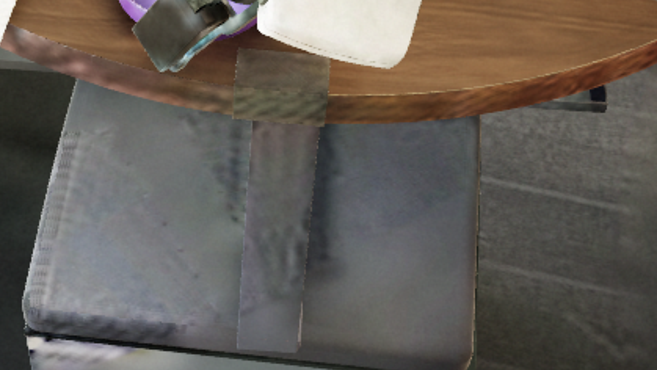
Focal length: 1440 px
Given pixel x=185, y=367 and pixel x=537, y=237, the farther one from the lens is pixel x=537, y=237.
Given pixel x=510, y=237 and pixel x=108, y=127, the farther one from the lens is pixel x=510, y=237.
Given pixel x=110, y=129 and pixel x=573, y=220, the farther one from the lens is pixel x=573, y=220.
